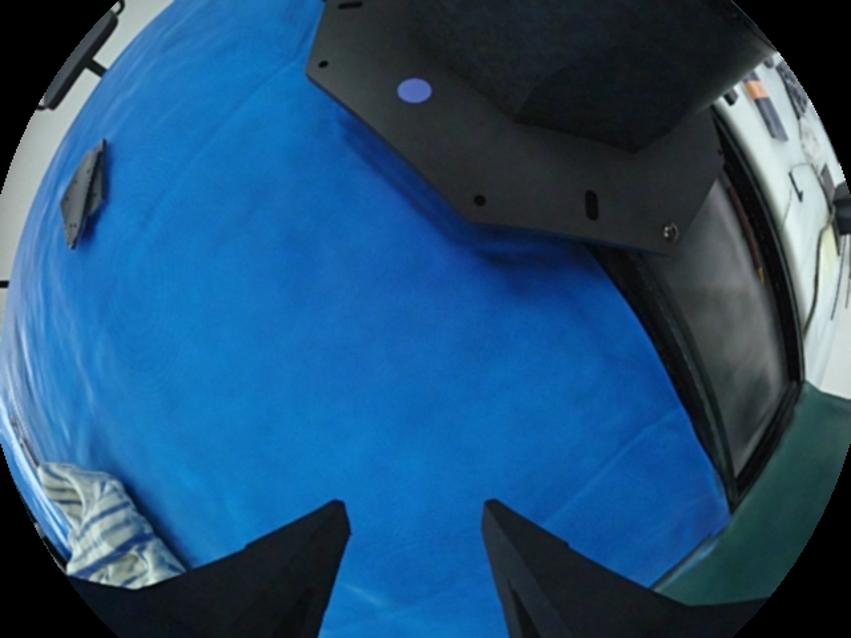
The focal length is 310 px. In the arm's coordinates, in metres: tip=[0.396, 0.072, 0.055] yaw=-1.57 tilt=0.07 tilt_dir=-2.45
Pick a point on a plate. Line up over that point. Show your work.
Plate: at (101, 201)
Going straight down, the gripper lands at: (412, 431)
Gap right in the picture ≈ -0.215 m
Gap up in the picture ≈ 0.134 m
Picture right, in the arm's axes = (cos(yaw), sin(yaw)) = (cos(-1.57), sin(-1.57)) = (0.001, -1.000)
Picture up, in the arm's axes = (-sin(yaw), cos(yaw)) = (1.000, 0.001)
Move = gap right × picture right + gap up × picture up = -0.215 × (0.001, -1.000) + 0.134 × (1.000, 0.001) = (0.134, 0.215) m
New position = tip + move = (0.396, 0.072) + (0.134, 0.215) = (0.530, 0.287) m
Distance to move = √(0.134² + 0.215²) = 0.253 m
Lined up before moving (within 0.02 m)? 0.253 ≥ 0.02, so no
